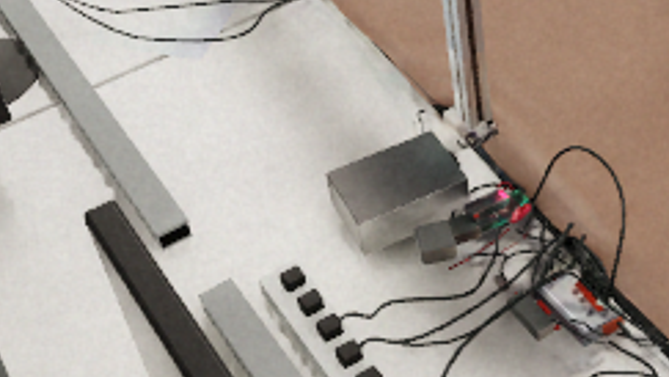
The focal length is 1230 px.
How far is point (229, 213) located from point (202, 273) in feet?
0.38

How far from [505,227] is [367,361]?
0.29 meters

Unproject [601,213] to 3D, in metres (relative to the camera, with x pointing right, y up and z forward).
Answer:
(0.371, -0.035, 1.685)

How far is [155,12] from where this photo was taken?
2169 mm

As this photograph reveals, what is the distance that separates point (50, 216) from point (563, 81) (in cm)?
80.0

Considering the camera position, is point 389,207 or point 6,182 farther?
point 6,182

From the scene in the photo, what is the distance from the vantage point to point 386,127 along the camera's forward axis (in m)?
1.89

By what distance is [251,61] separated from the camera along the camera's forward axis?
2.04m

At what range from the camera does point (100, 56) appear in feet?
6.90

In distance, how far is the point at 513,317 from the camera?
1.60 meters

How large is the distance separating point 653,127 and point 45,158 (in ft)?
3.06

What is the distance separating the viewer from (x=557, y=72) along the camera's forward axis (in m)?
1.91

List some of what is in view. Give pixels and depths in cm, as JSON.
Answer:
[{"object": "dark grey metal box", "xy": [425, 174], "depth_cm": 171.4}]

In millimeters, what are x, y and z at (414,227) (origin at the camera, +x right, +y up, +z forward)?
(112, -54, 1717)

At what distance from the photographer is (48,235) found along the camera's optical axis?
1.83m

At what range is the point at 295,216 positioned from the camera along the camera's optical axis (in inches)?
70.31

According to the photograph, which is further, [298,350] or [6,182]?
[6,182]
